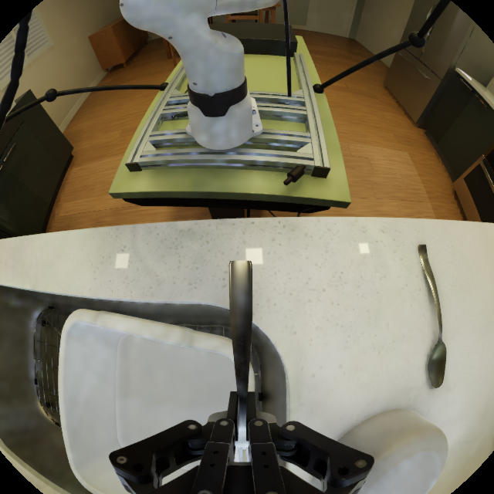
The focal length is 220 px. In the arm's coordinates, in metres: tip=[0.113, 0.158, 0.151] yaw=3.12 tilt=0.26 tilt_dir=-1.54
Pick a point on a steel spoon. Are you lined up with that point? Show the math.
Steel spoon: at (435, 361)
Spot straight below the gripper: (245, 375)
Offset right in the image ≈ 0.254 m
Offset up in the image ≈ -0.014 m (measured parallel to the ground, though from here the point appears above the landing spot)
Image right, in the arm's axes = (cos(yaw), sin(yaw)) = (cos(3.12), sin(3.12)) = (-1.000, 0.022)
Image up, in the arm's axes = (-sin(yaw), cos(yaw)) = (-0.022, -1.000)
Move = offset right * image right + offset up * image up = 0.254 * (-1.000, 0.022) + (-0.014) * (-0.022, -1.000) = (-0.254, 0.020) m
Target = tip + move = (0.113, 0.158) + (-0.254, 0.020) = (-0.141, 0.178) m
Length of the move = sqrt((-0.254)^2 + 0.020^2) = 0.255 m
Lined up (within 0.02 m)? 0.255 >= 0.02, so no
